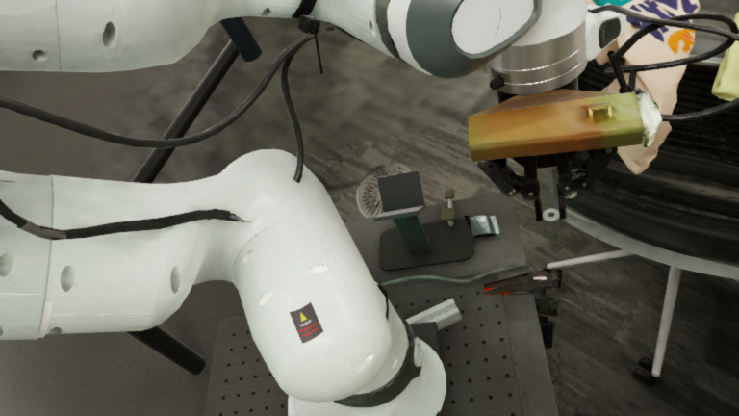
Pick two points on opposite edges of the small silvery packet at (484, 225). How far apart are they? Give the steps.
Physical size: about 4.9 cm
Edge pixels: (468, 227), (499, 224)
Size in pixels = sqrt((499 - 468)^2 + (227 - 224)^2) = 31 px
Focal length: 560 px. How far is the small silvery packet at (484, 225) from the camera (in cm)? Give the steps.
Depth = focal length * physical size / size in pixels = 560 * 4.9 / 31 = 88.5 cm
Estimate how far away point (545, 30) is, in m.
0.443
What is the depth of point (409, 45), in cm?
39.8
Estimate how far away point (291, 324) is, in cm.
39.8
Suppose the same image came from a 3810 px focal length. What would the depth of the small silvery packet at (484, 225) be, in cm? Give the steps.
Depth = focal length * physical size / size in pixels = 3810 * 4.9 / 31 = 602.2 cm
